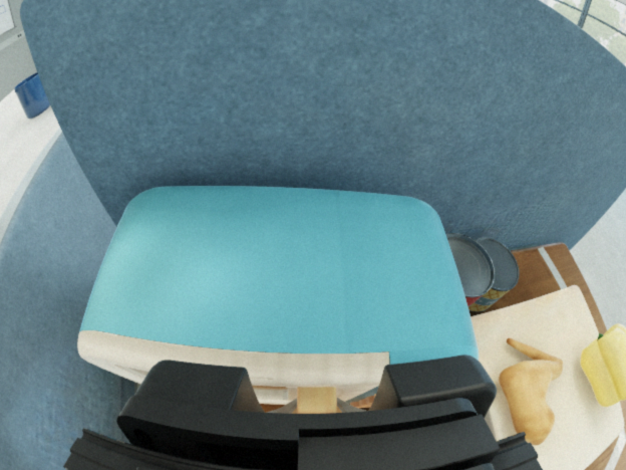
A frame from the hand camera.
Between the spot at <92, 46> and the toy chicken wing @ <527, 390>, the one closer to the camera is the spot at <92, 46>.
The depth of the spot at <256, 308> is 11 cm.
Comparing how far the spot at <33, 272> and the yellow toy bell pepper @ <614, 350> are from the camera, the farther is the spot at <33, 272>.
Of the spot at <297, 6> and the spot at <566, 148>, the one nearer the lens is the spot at <297, 6>.
